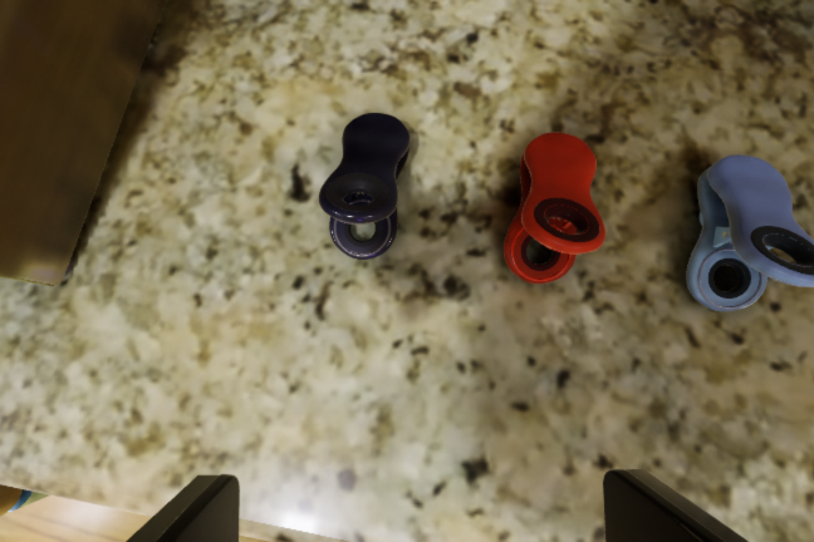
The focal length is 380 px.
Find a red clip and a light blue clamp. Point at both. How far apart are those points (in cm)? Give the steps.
Red clip: at (549, 181), depth ≈ 16.5 cm
Light blue clamp: at (756, 190), depth ≈ 16.4 cm
Gap across the image ≈ 9.0 cm
Depth gap = 16.5 − 16.4 = 0.1 cm
Straight-line distance = √(gap across the image² + depth gap²) = √(9.0² + 0.1²) = 9.0 cm
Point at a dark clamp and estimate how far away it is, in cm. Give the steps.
Location: (374, 143)
Opposite edges: (351, 256), (373, 113)
Span in pixels = √((373 − 351)² + (256 − 113)²) = 145 px
True span ≈ 7.1 cm
Depth = focal length × true span / span in pixels = 380 × 7.1 / 145 = 18.6 cm
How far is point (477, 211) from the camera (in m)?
0.19
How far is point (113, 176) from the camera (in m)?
0.20
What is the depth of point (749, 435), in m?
0.17
